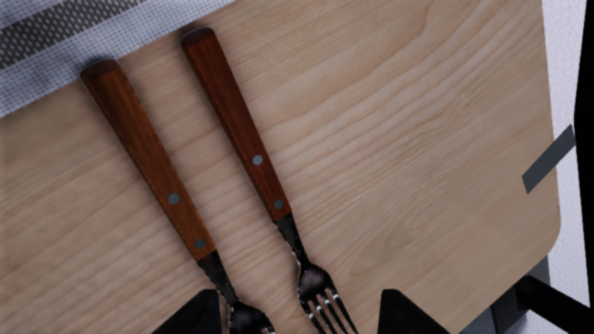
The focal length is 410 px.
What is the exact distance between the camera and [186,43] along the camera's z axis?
16.8 cm

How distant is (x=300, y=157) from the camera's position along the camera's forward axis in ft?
0.722

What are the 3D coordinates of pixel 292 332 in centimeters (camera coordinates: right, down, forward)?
(-0.3, 10.2, 25.3)

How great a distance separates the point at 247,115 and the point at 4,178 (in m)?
0.099

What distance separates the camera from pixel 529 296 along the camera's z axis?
1.447 meters

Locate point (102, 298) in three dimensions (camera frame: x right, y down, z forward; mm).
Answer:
(-90, 61, 192)

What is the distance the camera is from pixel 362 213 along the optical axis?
25.2cm

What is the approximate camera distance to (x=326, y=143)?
22.5cm

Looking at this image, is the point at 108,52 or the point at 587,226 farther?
the point at 587,226

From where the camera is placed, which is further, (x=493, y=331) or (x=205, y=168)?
(x=493, y=331)

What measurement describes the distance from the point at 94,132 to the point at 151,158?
0.025 metres

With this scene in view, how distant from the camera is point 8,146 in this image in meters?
0.158

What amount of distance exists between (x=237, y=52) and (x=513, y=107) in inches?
8.06

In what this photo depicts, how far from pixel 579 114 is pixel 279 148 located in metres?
1.149

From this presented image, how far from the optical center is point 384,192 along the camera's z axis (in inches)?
10.06

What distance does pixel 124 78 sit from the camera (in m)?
0.160

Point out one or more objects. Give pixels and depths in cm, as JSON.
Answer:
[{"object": "wooden handled utensil", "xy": [138, 125], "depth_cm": 16.7}]
